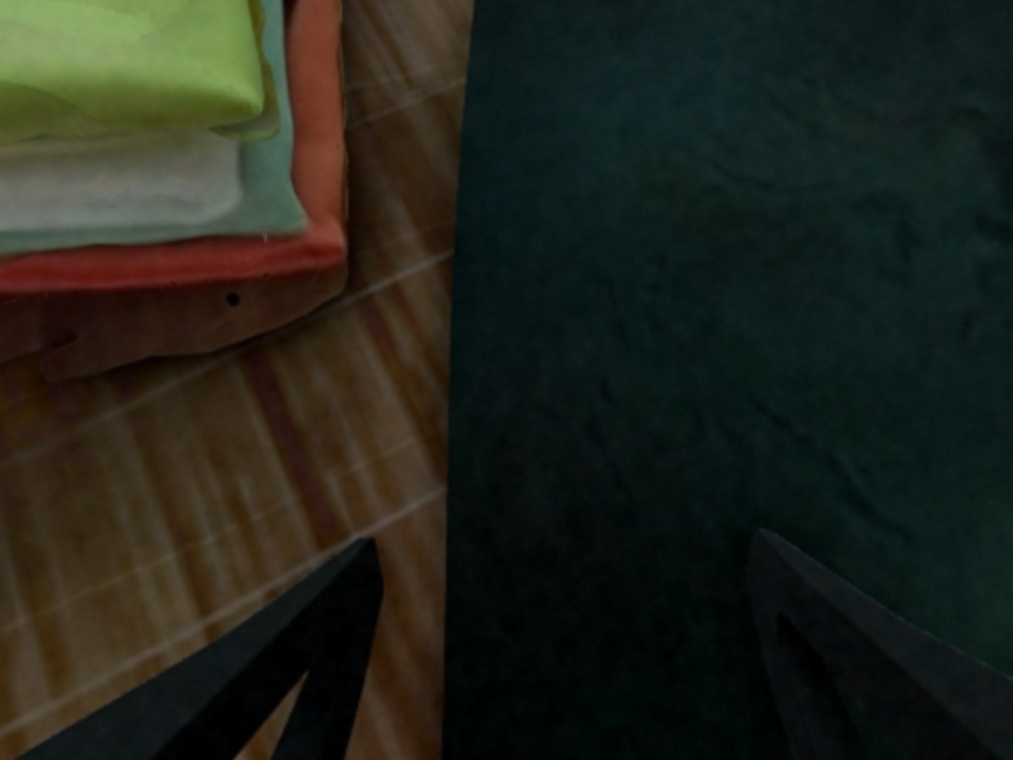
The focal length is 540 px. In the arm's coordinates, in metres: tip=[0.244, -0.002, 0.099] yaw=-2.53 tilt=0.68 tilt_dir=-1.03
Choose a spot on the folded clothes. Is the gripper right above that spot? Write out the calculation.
Folded clothes: pixel (71, 203)
Spot straight below the gripper: (562, 552)
Error right in the picture ≈ -0.098 m
Error up in the picture ≈ 0.071 m
Picture right, in the arm's axes = (cos(yaw), sin(yaw)) = (cos(-2.53), sin(-2.53)) = (-0.819, -0.574)
Picture up, in the arm's axes = (-sin(yaw), cos(yaw)) = (0.574, -0.819)
Move = error right × picture right + error up × picture up = -0.098 × (-0.819, -0.574) + 0.071 × (0.574, -0.819) = (0.121, -0.002) m
New position = tip + move = (0.244, -0.002) + (0.121, -0.002) = (0.365, -0.004) m
Length of the move = √(0.121² + (-0.002)²) = 0.121 m
Lined up (within 0.02 m)? 0.121 ≥ 0.02, so no
